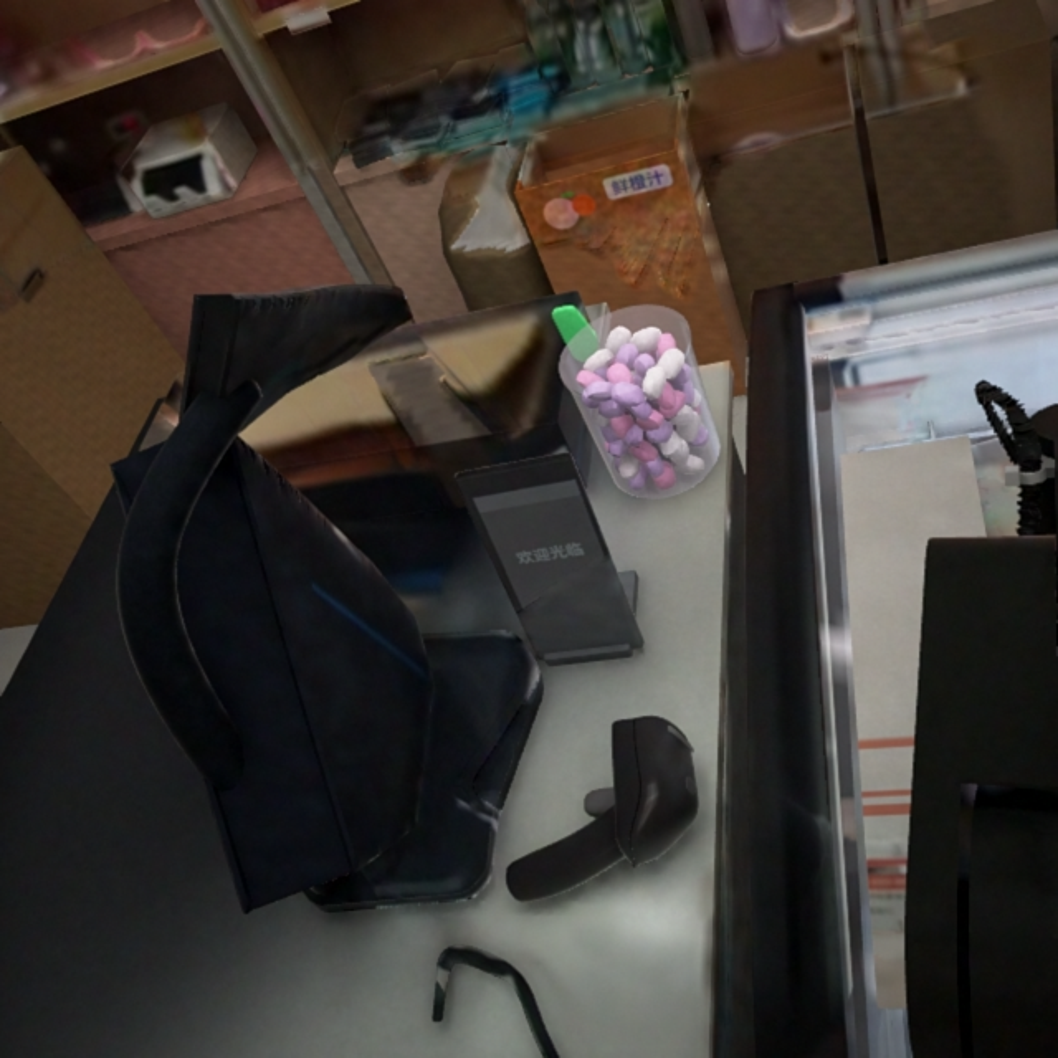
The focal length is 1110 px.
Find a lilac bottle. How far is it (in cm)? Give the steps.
Position in the image: (749, 20)
Opposite edges: (732, 28), (773, 19)
Size in the image = sqrt((773 - 732)^2 + (28 - 19)^2) = 42 px
Physical size ≈ 7.3 cm
Distance = focal length * physical size / size in the image = 1110 * 7.3 / 42 = 192.9 cm
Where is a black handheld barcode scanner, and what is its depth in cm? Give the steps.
Position in the image: (660, 819)
Opposite edges: (566, 890), (682, 731)
Size in the image = sqrt((682 - 566)^2 + (890 - 731)^2) = 197 px
Physical size ≈ 12.1 cm
Distance = focal length * physical size / size in the image = 1110 * 12.1 / 197 = 68.2 cm
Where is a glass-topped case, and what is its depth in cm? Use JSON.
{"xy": [799, 984], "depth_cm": 62.9}
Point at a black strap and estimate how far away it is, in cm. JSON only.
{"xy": [455, 954], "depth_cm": 69.1}
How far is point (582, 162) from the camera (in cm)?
204.7
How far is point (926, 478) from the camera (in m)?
0.83
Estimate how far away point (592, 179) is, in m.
1.86
